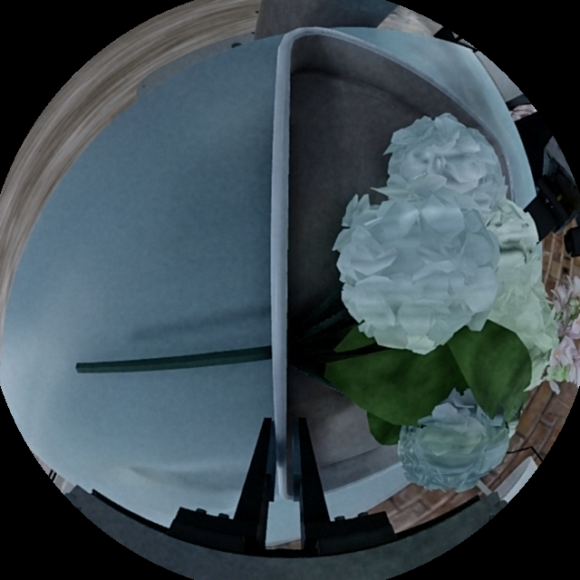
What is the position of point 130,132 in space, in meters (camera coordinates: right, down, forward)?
(-0.094, -0.093, 0.074)

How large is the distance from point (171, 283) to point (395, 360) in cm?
11.4

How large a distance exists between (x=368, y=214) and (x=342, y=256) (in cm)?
1.7

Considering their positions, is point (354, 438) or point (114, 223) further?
point (354, 438)

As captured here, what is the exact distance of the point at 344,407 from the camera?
0.125 meters

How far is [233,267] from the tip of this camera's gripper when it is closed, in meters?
0.101

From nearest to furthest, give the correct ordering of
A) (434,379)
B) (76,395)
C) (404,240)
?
(404,240), (434,379), (76,395)

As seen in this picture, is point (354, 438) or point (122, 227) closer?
point (122, 227)

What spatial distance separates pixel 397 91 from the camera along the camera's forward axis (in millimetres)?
79

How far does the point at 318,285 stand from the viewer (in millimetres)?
100

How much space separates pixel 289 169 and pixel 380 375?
97 millimetres

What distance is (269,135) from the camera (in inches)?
3.78

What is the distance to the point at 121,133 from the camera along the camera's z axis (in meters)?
0.072

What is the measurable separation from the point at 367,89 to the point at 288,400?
196 mm

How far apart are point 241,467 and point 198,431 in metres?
0.068

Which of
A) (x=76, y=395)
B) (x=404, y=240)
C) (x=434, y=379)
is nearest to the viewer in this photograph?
(x=404, y=240)

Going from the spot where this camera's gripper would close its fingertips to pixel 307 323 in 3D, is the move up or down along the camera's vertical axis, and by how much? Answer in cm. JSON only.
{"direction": "up", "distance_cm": 7.2}

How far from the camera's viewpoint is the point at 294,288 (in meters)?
0.098

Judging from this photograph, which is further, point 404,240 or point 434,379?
point 434,379

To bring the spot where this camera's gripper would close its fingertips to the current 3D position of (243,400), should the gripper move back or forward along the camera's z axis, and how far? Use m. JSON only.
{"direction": "forward", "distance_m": 0.028}

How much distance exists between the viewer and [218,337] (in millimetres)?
116

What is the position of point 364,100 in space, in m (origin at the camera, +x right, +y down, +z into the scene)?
(0.044, -0.111, 0.082)

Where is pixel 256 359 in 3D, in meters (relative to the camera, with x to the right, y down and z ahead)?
(-0.014, 0.030, 0.086)

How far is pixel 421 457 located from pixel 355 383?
53mm

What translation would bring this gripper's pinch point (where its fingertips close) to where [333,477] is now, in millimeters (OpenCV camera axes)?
(41, 79, 29)

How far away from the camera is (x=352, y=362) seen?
3.03 inches

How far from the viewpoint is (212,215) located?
10.0 cm
